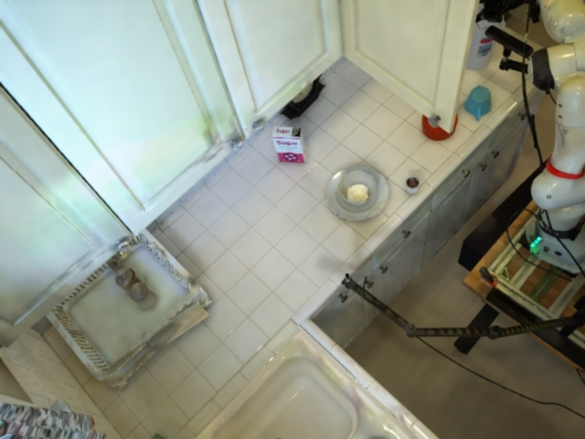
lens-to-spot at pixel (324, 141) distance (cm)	209
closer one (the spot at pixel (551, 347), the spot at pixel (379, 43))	spot at pixel (379, 43)
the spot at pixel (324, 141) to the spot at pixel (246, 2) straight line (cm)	92
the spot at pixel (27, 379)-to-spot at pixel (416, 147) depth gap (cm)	60
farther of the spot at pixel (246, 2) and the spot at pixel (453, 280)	spot at pixel (453, 280)
